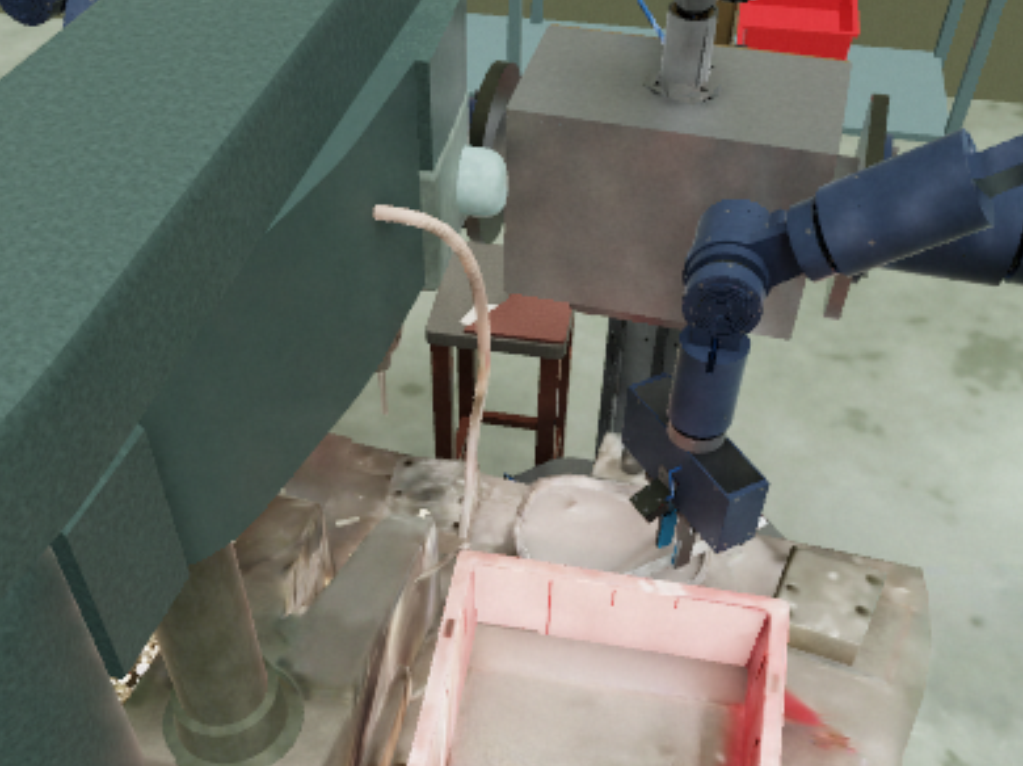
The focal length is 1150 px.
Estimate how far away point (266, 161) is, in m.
0.594
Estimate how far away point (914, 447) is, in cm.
254.1
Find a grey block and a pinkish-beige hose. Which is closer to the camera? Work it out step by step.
Grey block: at (811, 594), depth ≈ 115.4 cm
Pinkish-beige hose: at (483, 386), depth ≈ 94.4 cm
Compare the depths: 94.4 < 115.4
Closer to the camera: pinkish-beige hose
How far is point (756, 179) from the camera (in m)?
1.006
